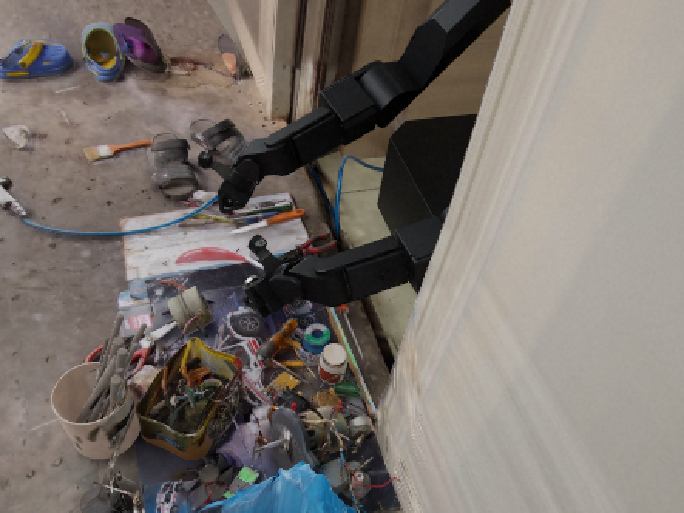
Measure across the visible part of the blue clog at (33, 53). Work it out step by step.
Physical span ≈ 11.0 cm
Opposite edges: (33, 39), (33, 78)
Apparent span = 78 − 39 = 39 px
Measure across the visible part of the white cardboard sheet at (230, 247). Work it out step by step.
Physical span ≈ 40.7 cm
Opposite edges: (126, 271), (305, 230)
Apparent span = √((305 − 126)² + (271 − 230)²) = 184 px
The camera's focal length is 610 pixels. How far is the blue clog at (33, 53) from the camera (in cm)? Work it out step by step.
Distance = focal length × physical span ÷ apparent span = 610 × 11.0 ÷ 39 = 172.1 cm
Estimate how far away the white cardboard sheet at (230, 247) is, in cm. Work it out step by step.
Distance = focal length × physical span ÷ apparent span = 610 × 40.7 ÷ 184 = 134.9 cm
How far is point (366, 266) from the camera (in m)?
1.026
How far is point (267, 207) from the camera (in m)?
1.429
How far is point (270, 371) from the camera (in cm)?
115.8
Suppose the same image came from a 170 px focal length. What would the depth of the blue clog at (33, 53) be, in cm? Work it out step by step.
Distance = focal length × physical span ÷ apparent span = 170 × 11.0 ÷ 39 = 47.9 cm
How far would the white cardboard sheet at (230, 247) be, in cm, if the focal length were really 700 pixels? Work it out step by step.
Distance = focal length × physical span ÷ apparent span = 700 × 40.7 ÷ 184 = 154.8 cm
